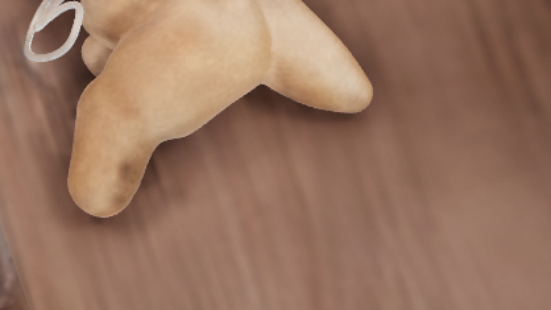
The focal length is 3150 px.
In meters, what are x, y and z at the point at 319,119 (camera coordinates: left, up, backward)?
(-0.011, 0.009, -0.779)

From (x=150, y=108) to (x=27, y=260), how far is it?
1.89 inches

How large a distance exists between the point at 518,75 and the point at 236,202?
0.259ft

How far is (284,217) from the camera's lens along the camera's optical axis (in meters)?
0.768

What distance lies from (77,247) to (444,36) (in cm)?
10.8

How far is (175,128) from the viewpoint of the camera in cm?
75.6

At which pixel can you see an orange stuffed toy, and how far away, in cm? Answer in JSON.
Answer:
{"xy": [168, 25], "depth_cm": 75.6}

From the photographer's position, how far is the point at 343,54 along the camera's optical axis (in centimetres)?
77.0

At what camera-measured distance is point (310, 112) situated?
0.780m

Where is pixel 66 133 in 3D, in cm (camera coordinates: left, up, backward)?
(5.1, 0.5, -77.4)

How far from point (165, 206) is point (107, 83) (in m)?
0.035

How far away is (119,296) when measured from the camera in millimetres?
757

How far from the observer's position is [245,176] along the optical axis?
30.38 inches

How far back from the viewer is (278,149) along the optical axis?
775 millimetres

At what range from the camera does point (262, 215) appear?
768 mm
